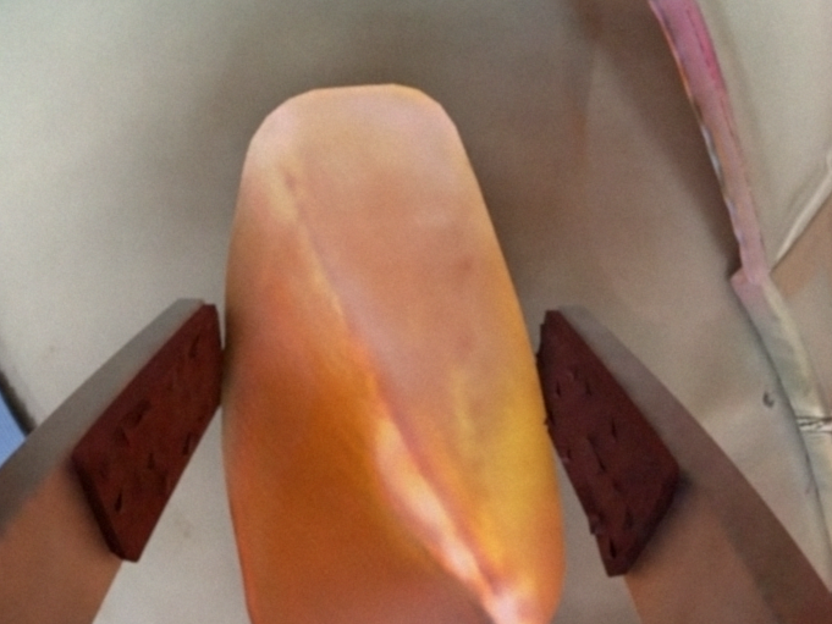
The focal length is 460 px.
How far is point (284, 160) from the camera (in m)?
0.08
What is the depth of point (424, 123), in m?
0.08
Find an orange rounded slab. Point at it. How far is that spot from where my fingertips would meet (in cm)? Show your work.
Where the fingertips would meet: at (379, 351), depth ~ 7.5 cm
Orange rounded slab: at (375, 559), depth ~ 6.6 cm
Ahead = object depth - fingertip depth = 6.6 - 7.5 = -0.9 cm
Right of the fingertips ~ -0.1 cm
Down from the fingertips ~ 3.3 cm
Total distance = sqrt(ahead**2 + right**2 + down**2) = sqrt((-0.9)**2 + (-0.1)**2 + 3.3**2) = 3.4 cm
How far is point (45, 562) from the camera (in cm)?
3.0
